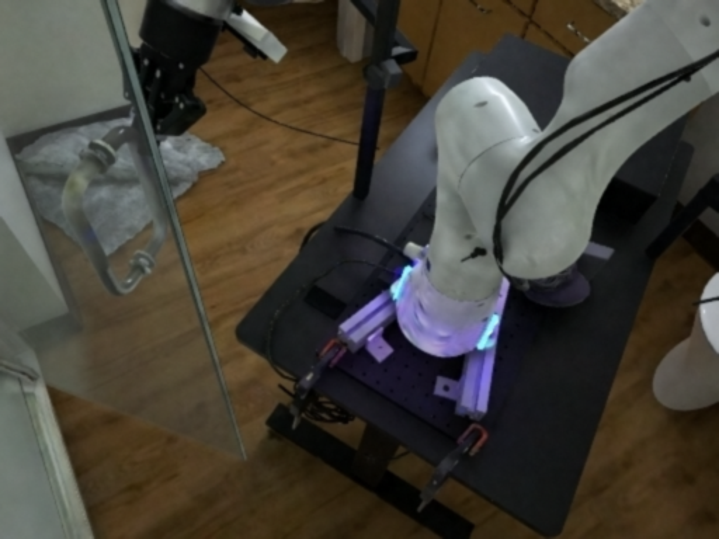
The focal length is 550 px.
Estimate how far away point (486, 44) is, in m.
1.88
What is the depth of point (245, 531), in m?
1.42
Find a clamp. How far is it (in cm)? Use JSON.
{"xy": [440, 469], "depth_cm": 78.0}
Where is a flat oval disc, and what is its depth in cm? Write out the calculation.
Pixel: (569, 294)
Edges: (536, 301), (588, 283)
Apparent size = √((588 - 536)² + (301 - 283)²) = 55 px
Actual size ≈ 10.0 cm
Depth = focal length · actual size / apparent size = 550 · 10.0 / 55 = 100.0 cm
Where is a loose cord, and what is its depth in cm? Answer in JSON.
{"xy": [348, 230], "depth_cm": 102.0}
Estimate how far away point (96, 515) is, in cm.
141.0
